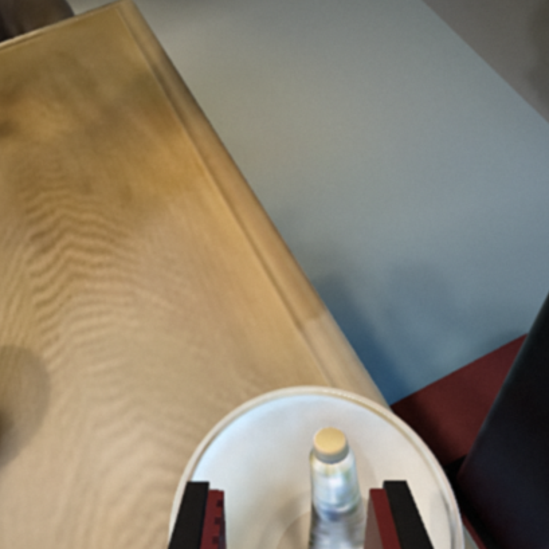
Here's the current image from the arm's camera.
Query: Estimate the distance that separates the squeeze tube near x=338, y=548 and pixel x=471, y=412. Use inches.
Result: Around 31.4 in.
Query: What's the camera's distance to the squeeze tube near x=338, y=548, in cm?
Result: I'd estimate 23.4 cm.
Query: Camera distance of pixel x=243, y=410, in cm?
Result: Close to 18.4 cm.
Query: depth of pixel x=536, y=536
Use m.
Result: Depth: 0.662 m.
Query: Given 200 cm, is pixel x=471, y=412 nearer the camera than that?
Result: yes
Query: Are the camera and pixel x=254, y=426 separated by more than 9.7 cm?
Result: yes
